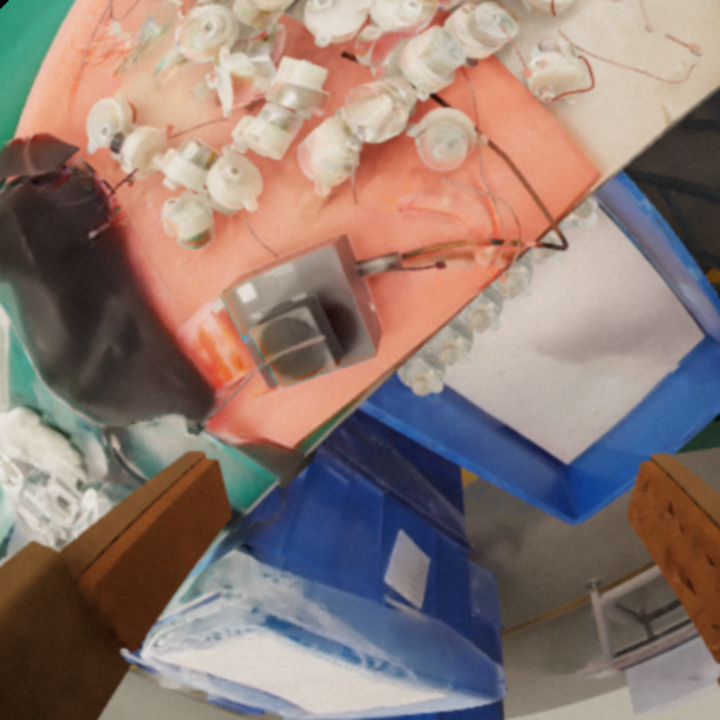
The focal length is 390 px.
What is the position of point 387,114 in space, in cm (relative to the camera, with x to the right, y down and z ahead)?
(0.9, -11.5, 16.0)

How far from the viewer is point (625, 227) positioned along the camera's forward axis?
0.45m

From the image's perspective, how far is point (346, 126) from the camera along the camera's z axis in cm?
17.4

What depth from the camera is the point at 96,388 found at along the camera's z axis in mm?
242

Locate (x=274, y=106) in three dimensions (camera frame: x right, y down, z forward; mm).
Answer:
(-49, -132, 175)

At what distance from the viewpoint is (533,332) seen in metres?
0.54

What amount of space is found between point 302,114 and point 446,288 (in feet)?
0.44

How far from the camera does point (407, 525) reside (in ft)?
1.91

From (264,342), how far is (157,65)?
206mm

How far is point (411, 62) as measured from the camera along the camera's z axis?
15.3 centimetres

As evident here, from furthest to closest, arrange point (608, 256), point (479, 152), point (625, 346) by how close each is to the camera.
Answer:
point (625, 346) > point (608, 256) > point (479, 152)

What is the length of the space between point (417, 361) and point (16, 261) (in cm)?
47.2

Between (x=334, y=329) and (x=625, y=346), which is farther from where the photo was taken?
(x=625, y=346)

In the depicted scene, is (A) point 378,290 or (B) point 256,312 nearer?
(B) point 256,312

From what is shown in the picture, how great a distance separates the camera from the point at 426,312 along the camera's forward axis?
0.25 m

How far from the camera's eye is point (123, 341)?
0.24m

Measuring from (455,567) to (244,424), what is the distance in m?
0.47
